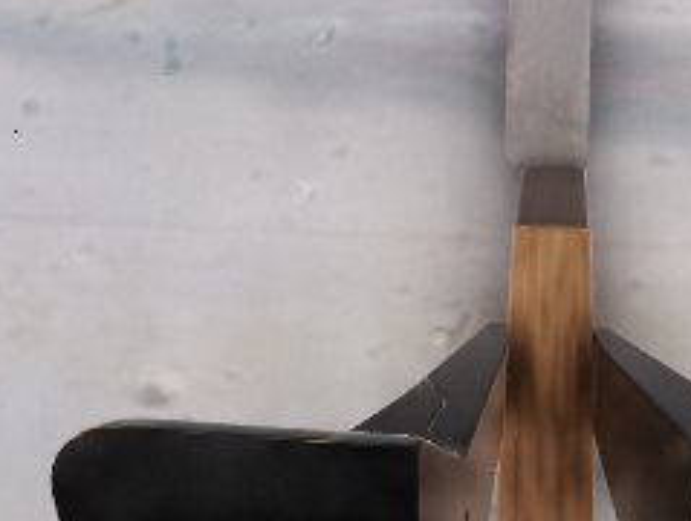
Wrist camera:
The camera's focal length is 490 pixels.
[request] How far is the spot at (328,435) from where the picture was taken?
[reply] about 3.9 cm
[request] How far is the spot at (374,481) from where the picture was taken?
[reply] about 3.8 cm
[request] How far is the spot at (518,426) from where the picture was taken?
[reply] about 9.5 cm
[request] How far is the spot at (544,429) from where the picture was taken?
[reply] about 9.2 cm
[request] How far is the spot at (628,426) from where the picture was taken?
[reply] about 7.0 cm
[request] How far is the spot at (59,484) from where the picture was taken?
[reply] about 4.7 cm
